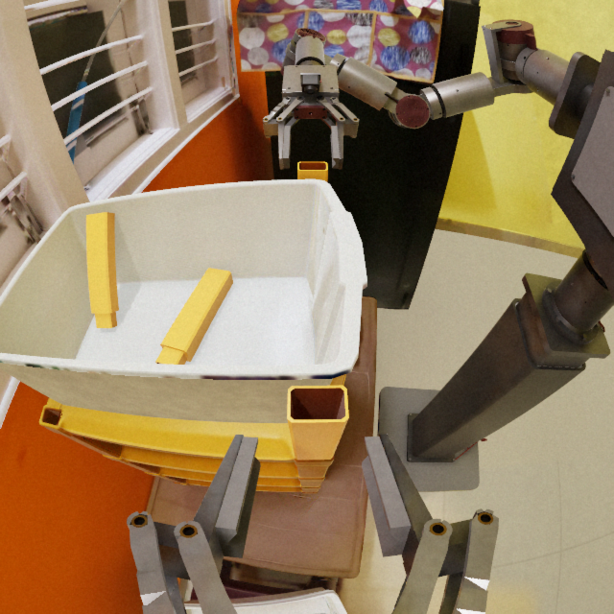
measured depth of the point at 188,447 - 26cm
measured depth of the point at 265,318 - 36cm
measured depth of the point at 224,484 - 11cm
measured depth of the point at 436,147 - 85cm
